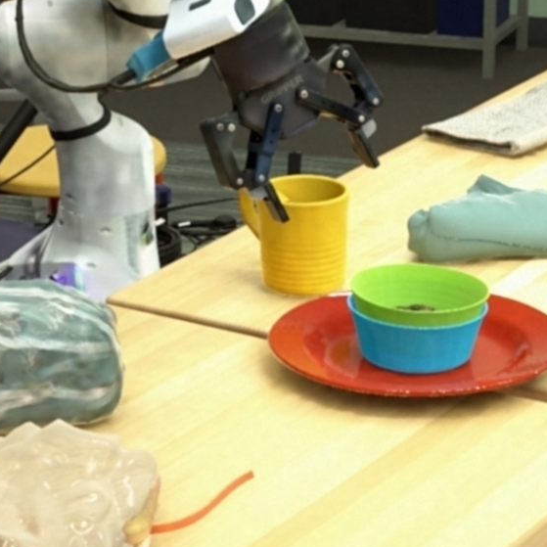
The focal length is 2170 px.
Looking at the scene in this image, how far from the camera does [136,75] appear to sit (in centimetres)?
181.2

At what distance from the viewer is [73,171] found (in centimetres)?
246.5

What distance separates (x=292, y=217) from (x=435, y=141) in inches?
21.99

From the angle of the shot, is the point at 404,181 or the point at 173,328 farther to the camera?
the point at 404,181

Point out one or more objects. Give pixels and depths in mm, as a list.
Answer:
- green bowl (372, 295): 1909 mm
- bread bag (4, 353): 1723 mm

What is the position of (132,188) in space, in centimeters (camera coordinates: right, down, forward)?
(-16.0, -9.7, 247.1)

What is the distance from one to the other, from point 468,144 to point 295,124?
0.779 meters

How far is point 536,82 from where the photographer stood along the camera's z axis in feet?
9.186

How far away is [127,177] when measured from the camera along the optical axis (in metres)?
2.463

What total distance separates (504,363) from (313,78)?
0.307m

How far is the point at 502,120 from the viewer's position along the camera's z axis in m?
2.588

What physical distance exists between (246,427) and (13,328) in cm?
20.7

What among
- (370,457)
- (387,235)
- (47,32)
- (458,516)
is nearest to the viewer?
(458,516)

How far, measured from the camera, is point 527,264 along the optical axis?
2.138m

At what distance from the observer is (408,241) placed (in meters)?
2.145

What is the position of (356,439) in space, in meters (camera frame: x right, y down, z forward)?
(0.067, 0.134, 1.745)

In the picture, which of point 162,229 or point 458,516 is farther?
point 162,229

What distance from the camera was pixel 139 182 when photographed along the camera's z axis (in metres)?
2.475
